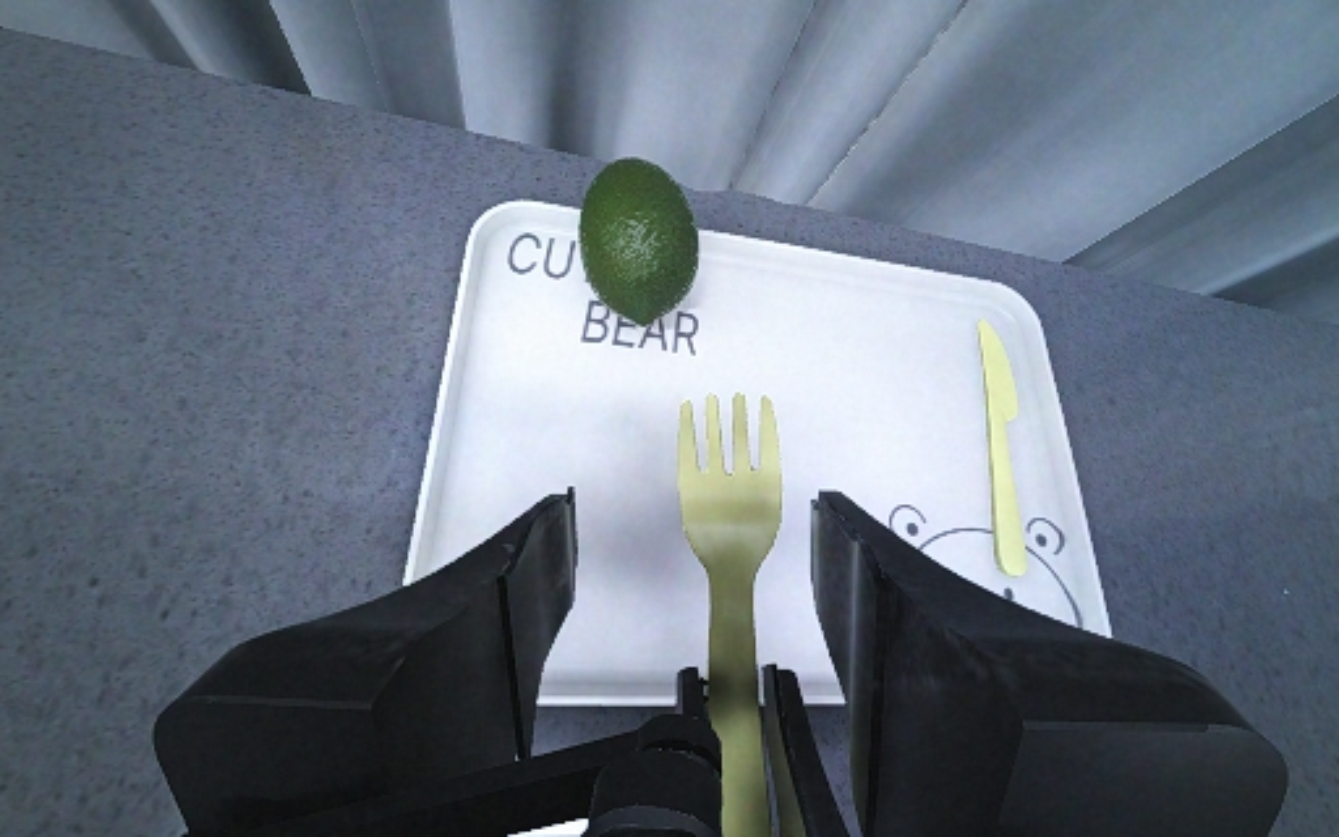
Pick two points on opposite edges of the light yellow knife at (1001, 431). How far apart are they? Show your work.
True span: about 16.1 cm
Endpoints: (995, 332), (1012, 577)
Apparent span = sqrt((1012 - 995)^2 + (577 - 332)^2) = 246 px
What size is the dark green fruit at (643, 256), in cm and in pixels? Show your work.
True span: about 8.0 cm
Endpoints: (612, 162), (663, 316)
Apparent span = sqrt((663 - 612)^2 + (316 - 162)^2) = 162 px
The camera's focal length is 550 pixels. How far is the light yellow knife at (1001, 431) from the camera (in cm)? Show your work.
Distance from the camera = focal length * true span / apparent span = 550 * 16.1 / 246 = 36.0 cm
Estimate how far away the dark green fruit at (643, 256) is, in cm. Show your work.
Distance from the camera = focal length * true span / apparent span = 550 * 8.0 / 162 = 27.2 cm
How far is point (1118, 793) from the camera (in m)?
0.043
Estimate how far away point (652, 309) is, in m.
0.287
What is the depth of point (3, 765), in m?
0.207
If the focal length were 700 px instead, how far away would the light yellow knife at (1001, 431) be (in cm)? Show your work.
Distance from the camera = focal length * true span / apparent span = 700 * 16.1 / 246 = 45.8 cm
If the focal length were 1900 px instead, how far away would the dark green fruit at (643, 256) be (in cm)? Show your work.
Distance from the camera = focal length * true span / apparent span = 1900 * 8.0 / 162 = 93.8 cm
